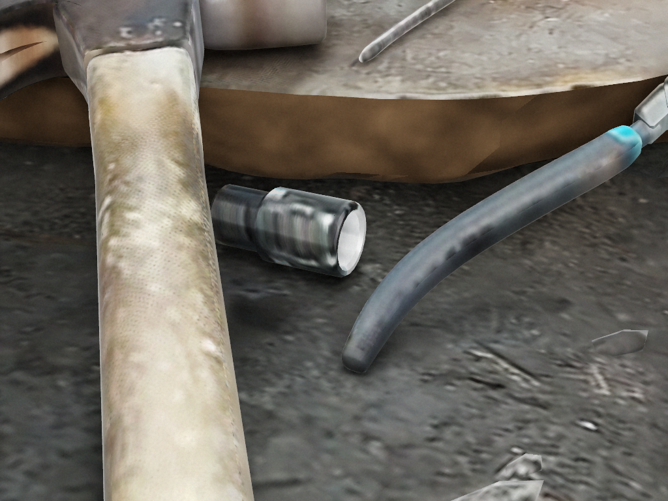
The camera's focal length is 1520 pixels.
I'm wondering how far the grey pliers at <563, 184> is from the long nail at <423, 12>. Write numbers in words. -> eighty-two millimetres
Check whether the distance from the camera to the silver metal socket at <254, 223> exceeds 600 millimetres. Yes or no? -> no
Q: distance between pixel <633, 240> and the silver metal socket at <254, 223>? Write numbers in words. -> one hundred sixteen millimetres
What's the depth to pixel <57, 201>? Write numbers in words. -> four hundred fifty-six millimetres
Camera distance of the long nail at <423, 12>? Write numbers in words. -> four hundred forty-one millimetres
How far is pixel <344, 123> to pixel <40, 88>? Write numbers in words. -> eighty-eight millimetres
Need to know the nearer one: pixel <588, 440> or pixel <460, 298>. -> pixel <588, 440>
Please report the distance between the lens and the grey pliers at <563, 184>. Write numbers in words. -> three hundred eighty-seven millimetres
